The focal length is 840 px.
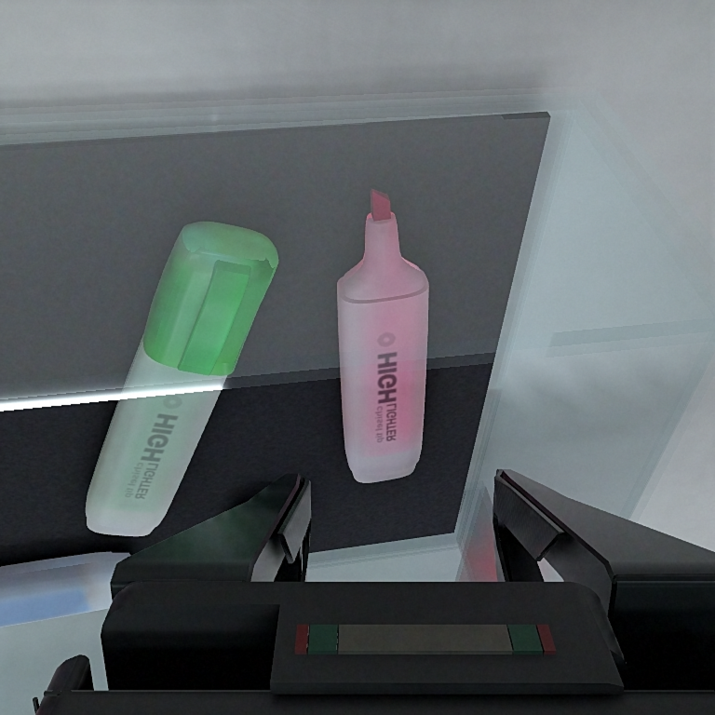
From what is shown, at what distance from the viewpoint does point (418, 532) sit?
1.053ft

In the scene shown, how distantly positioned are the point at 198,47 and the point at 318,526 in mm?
179

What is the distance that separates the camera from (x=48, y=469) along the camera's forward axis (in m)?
0.255

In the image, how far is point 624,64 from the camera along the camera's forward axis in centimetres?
20.4

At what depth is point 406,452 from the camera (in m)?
0.262

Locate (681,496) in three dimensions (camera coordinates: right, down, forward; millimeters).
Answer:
(138, 59, 359)

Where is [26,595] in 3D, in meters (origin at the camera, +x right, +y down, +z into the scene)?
(-0.108, 0.078, 0.277)

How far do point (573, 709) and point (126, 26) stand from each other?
6.02 inches

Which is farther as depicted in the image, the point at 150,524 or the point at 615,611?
the point at 150,524

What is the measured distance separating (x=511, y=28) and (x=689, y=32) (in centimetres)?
4.5

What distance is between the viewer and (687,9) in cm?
19.7

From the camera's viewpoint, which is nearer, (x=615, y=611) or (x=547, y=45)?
(x=615, y=611)

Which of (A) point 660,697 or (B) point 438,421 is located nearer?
(A) point 660,697

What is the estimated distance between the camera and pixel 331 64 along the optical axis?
0.190 metres

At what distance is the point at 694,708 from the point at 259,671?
0.058 meters

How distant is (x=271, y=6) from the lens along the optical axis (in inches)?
7.02

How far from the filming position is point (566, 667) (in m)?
0.105
